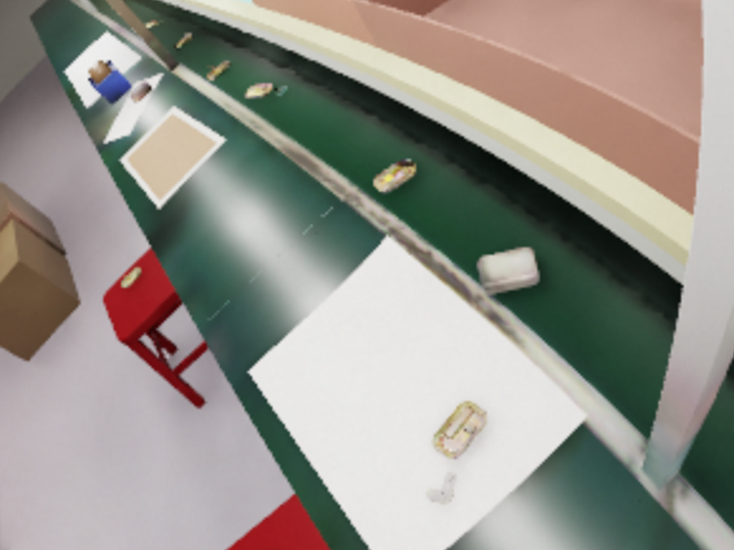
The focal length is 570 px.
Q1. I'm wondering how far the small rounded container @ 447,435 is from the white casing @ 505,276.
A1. 26.4 cm

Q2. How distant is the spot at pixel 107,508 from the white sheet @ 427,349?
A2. 167.5 cm

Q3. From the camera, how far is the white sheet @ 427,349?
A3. 87.3 cm

